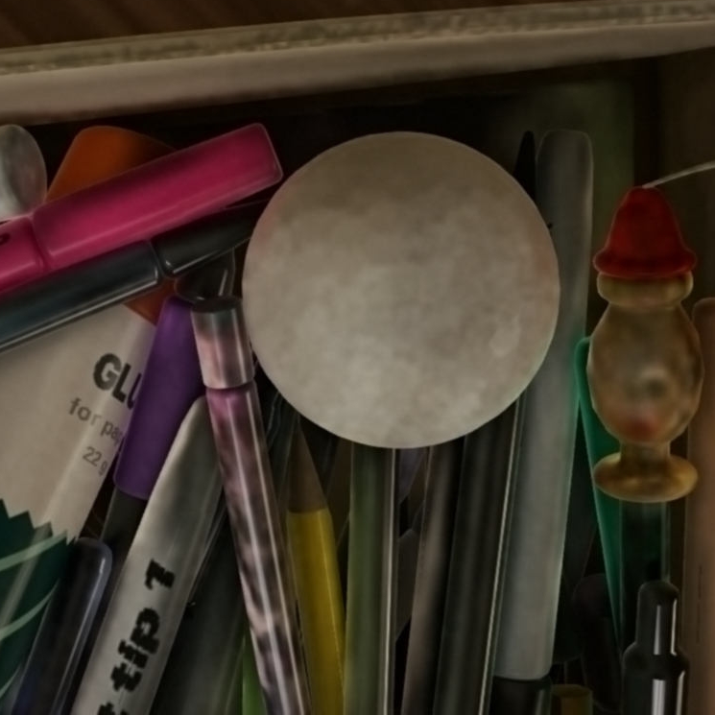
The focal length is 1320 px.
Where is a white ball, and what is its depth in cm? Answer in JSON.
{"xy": [369, 307], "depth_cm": 15.8}
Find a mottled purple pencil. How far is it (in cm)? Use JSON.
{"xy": [258, 583], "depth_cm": 19.0}
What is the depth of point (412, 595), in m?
0.207
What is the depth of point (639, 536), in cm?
17.9
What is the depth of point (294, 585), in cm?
20.6
